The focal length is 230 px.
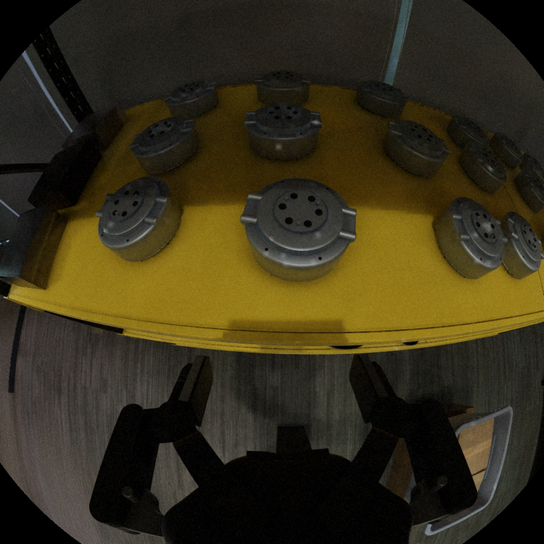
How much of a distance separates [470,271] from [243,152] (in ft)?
1.03

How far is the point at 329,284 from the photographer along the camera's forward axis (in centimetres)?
20.4

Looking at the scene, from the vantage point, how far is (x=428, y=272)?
0.20 meters

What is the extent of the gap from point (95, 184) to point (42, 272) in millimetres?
165

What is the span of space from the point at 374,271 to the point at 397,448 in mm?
1366

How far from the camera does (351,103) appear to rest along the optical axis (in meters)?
0.33

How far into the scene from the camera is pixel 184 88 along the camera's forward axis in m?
0.29

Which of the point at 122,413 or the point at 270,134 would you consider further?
the point at 270,134

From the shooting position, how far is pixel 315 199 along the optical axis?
0.598 feet

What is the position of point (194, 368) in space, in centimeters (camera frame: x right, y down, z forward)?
(-4.1, 5.1, 11.0)

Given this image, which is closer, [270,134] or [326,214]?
[326,214]

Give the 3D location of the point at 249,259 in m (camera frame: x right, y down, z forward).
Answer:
(-0.021, -0.012, 0.216)

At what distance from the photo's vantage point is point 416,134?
8.84 inches

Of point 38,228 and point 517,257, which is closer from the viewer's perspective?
point 517,257

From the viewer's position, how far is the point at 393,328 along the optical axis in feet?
0.61

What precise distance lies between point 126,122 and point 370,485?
0.60 metres

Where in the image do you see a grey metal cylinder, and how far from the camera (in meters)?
(295, 220), 0.176 meters

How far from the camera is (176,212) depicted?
0.23 m
